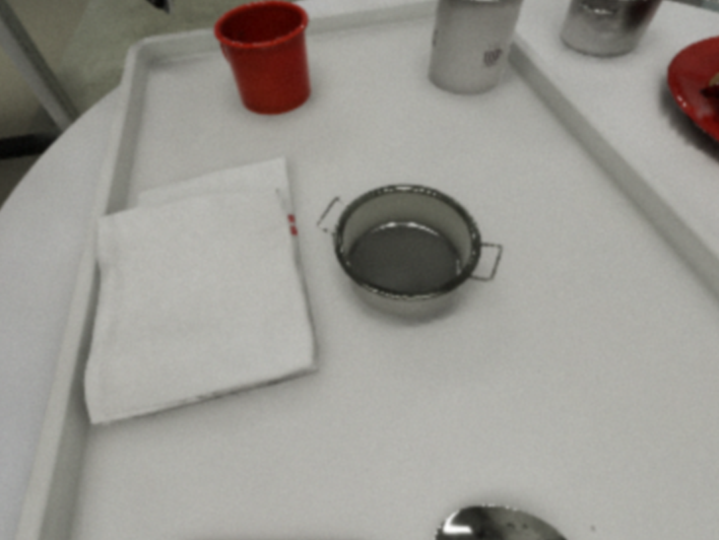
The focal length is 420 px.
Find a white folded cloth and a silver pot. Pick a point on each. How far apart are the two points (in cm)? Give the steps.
White folded cloth: pixel (168, 263), depth: about 30.7 cm
Silver pot: pixel (416, 274), depth: about 30.8 cm
Offset in the image plane: about 18.3 cm
Depth offset = 30.8 - 30.7 = 0.1 cm
Total distance = sqrt(offset in the image plane^2 + depth offset^2) = sqrt(18.3^2 + 0.1^2) = 18.3 cm
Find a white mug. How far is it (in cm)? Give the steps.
Location: (481, 54)
Opposite edges: (467, 94), (480, 2)
Apparent size = sqrt((480 - 467)^2 + (94 - 2)^2) = 93 px
Actual size: about 8.8 cm
Distance from the camera = focal length * actual size / apparent size = 420 * 8.8 / 93 = 39.7 cm
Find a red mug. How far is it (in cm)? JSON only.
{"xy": [249, 50], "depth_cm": 38.5}
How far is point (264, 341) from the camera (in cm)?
26.7
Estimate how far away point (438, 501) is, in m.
0.222
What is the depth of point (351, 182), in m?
0.374
